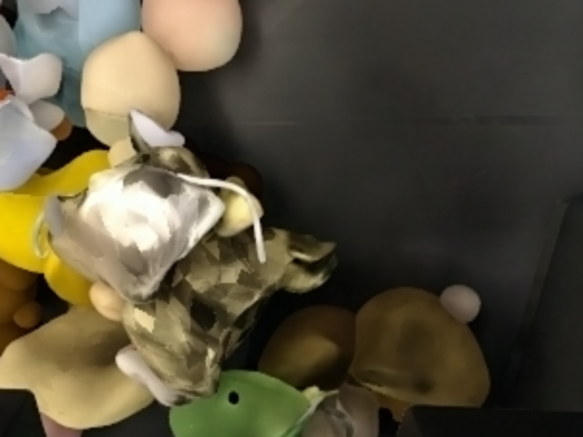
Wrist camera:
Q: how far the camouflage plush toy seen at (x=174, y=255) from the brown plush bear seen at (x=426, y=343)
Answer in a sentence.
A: Going straight from the camouflage plush toy seen at (x=174, y=255) to the brown plush bear seen at (x=426, y=343) covers 77 millimetres.
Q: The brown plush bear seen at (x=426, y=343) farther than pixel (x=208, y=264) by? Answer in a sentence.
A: Depth-wise, the brown plush bear seen at (x=426, y=343) exceeds pixel (x=208, y=264) by 28 millimetres.
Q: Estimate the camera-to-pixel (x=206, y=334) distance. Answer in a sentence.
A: Relative to the camera, pixel (x=206, y=334) sits at a depth of 110 millimetres.
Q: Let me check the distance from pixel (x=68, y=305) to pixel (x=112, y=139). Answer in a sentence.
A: Pixel (x=68, y=305) and pixel (x=112, y=139) sit about 83 millimetres from each other.
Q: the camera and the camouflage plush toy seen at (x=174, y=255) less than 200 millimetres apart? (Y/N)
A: Y
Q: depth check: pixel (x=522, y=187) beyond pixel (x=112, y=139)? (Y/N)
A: Y
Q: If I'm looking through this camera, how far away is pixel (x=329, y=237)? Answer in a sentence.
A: From where the picture was taken, pixel (x=329, y=237) is about 168 millimetres away.
